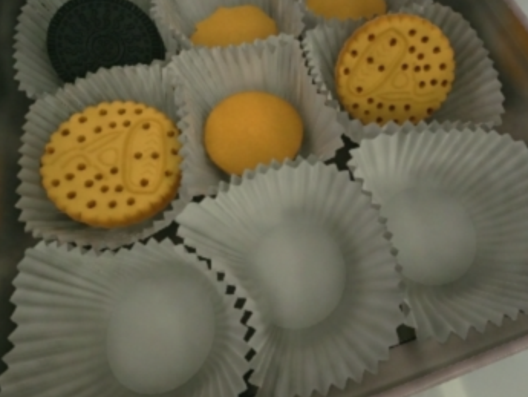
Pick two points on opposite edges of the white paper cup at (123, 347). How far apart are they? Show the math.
Physical span ≈ 6.4 cm
Opposite edges: (14, 347), (250, 347)
Span in the image = 250 - 14 = 236 px
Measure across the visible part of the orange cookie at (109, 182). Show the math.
Physical span ≈ 4.7 cm
Opposite edges: (107, 228), (115, 101)
Span in the image = √((115 - 107)² + (228 - 101)²) = 127 px
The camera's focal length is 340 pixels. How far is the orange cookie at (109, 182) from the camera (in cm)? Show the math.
Distance = focal length × physical span / span in the image = 340 × 4.7 / 127 = 12.6 cm
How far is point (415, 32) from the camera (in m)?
0.13
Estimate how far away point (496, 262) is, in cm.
13.2
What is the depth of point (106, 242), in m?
0.11
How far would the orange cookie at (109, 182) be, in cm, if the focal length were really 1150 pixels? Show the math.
Distance = focal length × physical span / span in the image = 1150 × 4.7 / 127 = 42.6 cm
